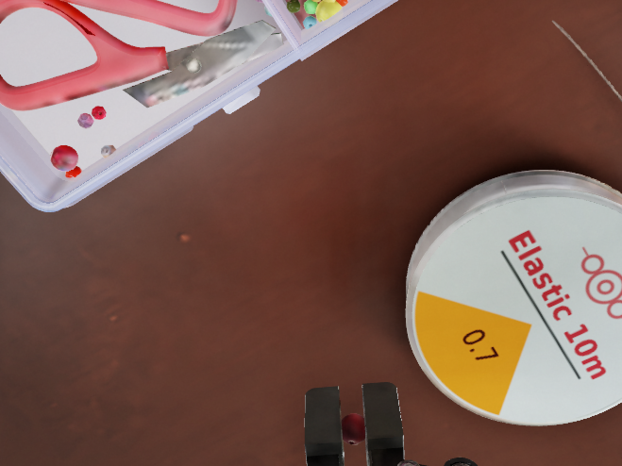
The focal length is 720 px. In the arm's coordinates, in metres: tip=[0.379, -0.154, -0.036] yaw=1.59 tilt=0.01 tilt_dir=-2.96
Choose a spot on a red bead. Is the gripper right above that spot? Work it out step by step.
Red bead: pixel (65, 157)
Going straight down, the gripper lands at: (347, 337)
Gap right in the picture ~ -0.062 m
Gap up in the picture ~ 0.060 m
Picture right, in the arm's axes = (cos(yaw), sin(yaw)) = (cos(1.59), sin(1.59)) = (-0.019, 1.000)
Picture up, in the arm's axes = (-sin(yaw), cos(yaw)) = (-1.000, -0.019)
Move = gap right * picture right + gap up * picture up = -0.062 * (-0.019, 1.000) + 0.060 * (-1.000, -0.019) = (-0.059, -0.063) m
New position = tip + move = (0.379, -0.154) + (-0.059, -0.063) = (0.320, -0.217) m
Distance to move = sqrt((-0.059)**2 + (-0.063)**2) = 0.086 m
Lined up (within 0.02 m)? 0.086 >= 0.02, so no
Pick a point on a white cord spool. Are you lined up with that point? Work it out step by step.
White cord spool: pixel (594, 280)
Going straight down, the gripper lands at: (347, 337)
Gap right in the picture ~ 0.059 m
Gap up in the picture ~ 0.025 m
Picture right, in the arm's axes = (cos(yaw), sin(yaw)) = (cos(1.59), sin(1.59)) = (-0.019, 1.000)
Picture up, in the arm's axes = (-sin(yaw), cos(yaw)) = (-1.000, -0.019)
Move = gap right * picture right + gap up * picture up = 0.059 * (-0.019, 1.000) + 0.025 * (-1.000, -0.019) = (-0.026, 0.059) m
New position = tip + move = (0.379, -0.154) + (-0.026, 0.059) = (0.353, -0.095) m
Distance to move = sqrt((-0.026)**2 + 0.059**2) = 0.064 m
Lined up (within 0.02 m)? 0.064 >= 0.02, so no
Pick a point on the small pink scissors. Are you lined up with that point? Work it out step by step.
Small pink scissors: pixel (138, 63)
Going straight down, the gripper lands at: (347, 337)
Gap right in the picture ~ -0.041 m
Gap up in the picture ~ 0.080 m
Picture right, in the arm's axes = (cos(yaw), sin(yaw)) = (cos(1.59), sin(1.59)) = (-0.019, 1.000)
Picture up, in the arm's axes = (-sin(yaw), cos(yaw)) = (-1.000, -0.019)
Move = gap right * picture right + gap up * picture up = -0.041 * (-0.019, 1.000) + 0.080 * (-1.000, -0.019) = (-0.079, -0.043) m
New position = tip + move = (0.379, -0.154) + (-0.079, -0.043) = (0.300, -0.197) m
Distance to move = sqrt((-0.079)**2 + (-0.043)**2) = 0.090 m
Lined up (within 0.02 m)? 0.090 >= 0.02, so no
